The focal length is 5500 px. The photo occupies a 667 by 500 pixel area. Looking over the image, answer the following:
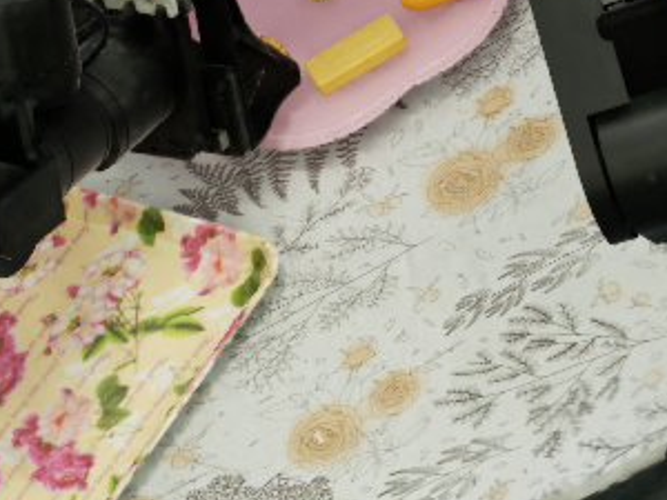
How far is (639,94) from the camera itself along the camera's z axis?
231.2 centimetres

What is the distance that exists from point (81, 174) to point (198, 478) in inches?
6.52

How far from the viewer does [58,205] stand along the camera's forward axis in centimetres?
273.9

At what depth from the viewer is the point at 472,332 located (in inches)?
109.74

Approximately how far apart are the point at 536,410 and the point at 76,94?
28.2 cm

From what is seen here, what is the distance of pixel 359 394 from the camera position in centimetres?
278.7

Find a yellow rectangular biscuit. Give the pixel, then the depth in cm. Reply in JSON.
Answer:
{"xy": [356, 47], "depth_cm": 293.3}

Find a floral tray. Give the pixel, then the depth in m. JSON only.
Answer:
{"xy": [3, 412], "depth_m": 2.870}

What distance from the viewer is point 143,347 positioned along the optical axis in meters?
2.864

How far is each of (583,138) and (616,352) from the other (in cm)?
44.9

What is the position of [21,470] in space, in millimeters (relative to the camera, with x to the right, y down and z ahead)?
(-161, 113, 2836)

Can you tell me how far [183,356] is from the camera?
284.9 centimetres

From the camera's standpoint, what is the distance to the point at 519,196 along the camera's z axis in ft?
9.320

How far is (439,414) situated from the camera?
2757mm

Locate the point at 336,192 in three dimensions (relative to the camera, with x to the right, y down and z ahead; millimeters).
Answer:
(2, -30, 2893)

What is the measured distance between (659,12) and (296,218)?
618 millimetres
